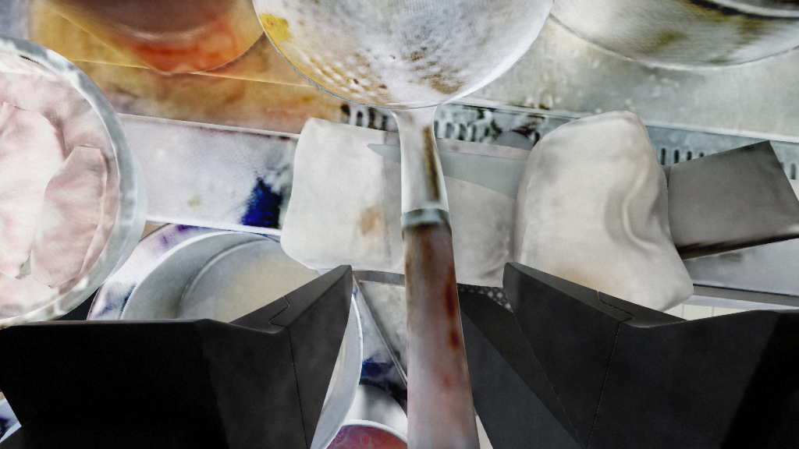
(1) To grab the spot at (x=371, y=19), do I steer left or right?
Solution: Left
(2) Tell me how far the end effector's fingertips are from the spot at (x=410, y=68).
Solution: 21.9 cm
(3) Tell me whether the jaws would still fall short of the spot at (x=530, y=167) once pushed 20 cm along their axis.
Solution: No
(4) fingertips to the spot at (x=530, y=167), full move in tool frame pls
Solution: 7.0 cm right, 3.4 cm up, 7.7 cm forward
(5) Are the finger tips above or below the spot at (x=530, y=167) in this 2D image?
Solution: Below
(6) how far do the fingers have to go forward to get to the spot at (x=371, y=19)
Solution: 21.8 cm
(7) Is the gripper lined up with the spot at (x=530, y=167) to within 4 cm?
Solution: No
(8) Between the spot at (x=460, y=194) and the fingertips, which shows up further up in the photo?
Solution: The spot at (x=460, y=194)
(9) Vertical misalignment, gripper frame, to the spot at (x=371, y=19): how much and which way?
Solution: 15.9 cm up
